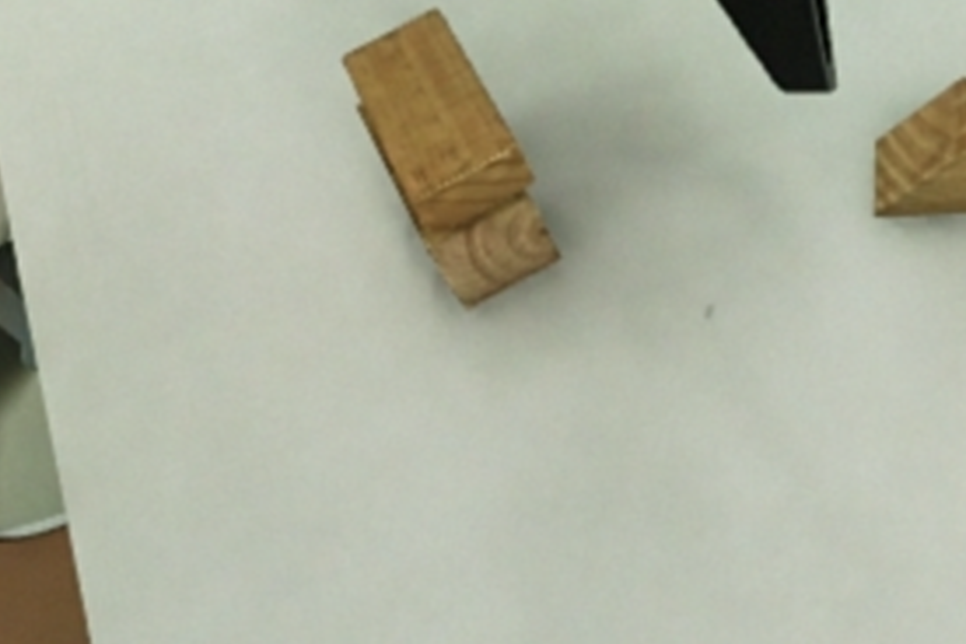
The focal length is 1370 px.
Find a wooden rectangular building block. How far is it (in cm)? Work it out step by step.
Pixel: (446, 131)
Edges: (385, 146), (489, 94)
Apparent size = sqrt((489 - 385)**2 + (146 - 94)**2) = 116 px
Real size ~ 2.9 cm
Depth = focal length * real size / apparent size = 1370 * 2.9 / 116 = 34.2 cm
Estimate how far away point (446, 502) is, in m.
0.330
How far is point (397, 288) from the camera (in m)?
0.372
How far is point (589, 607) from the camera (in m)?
0.305
